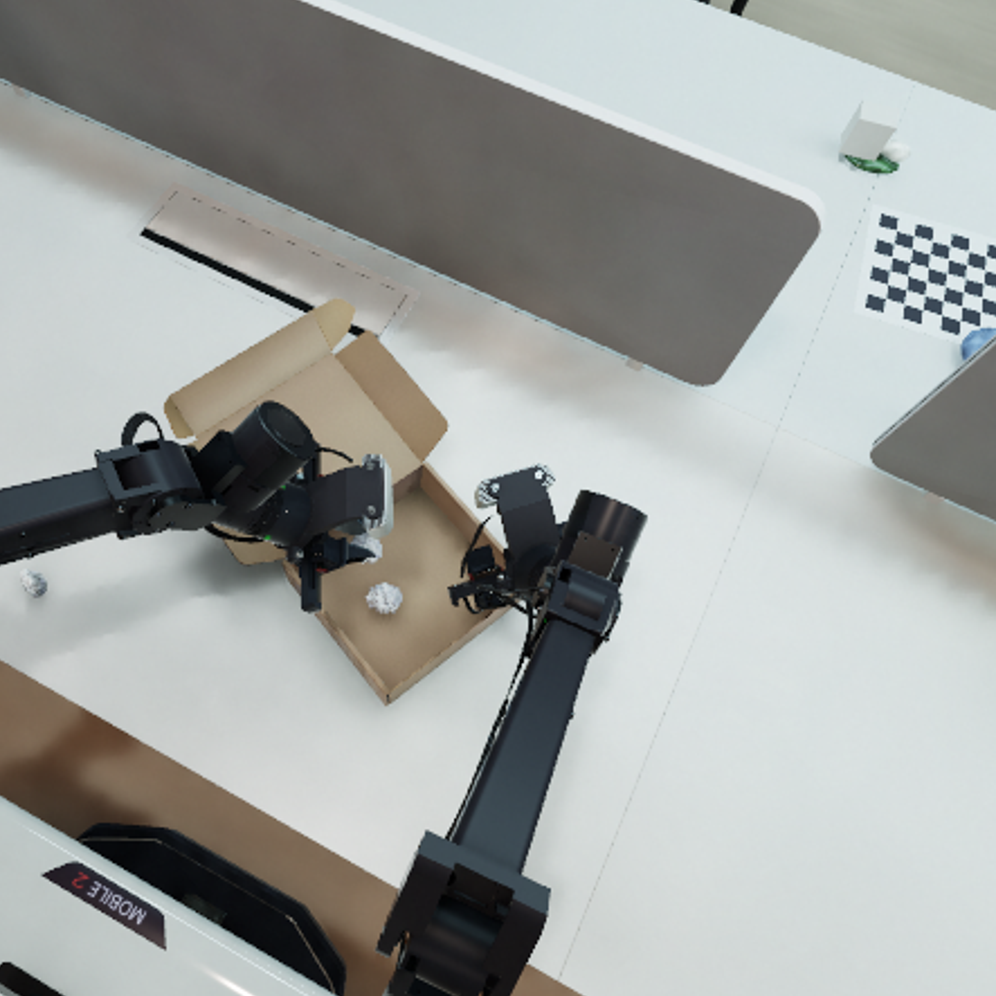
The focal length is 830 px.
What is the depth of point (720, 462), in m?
1.045
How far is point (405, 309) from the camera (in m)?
1.117
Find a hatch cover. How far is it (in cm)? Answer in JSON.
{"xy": [237, 248], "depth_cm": 114.6}
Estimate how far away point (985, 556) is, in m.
1.007
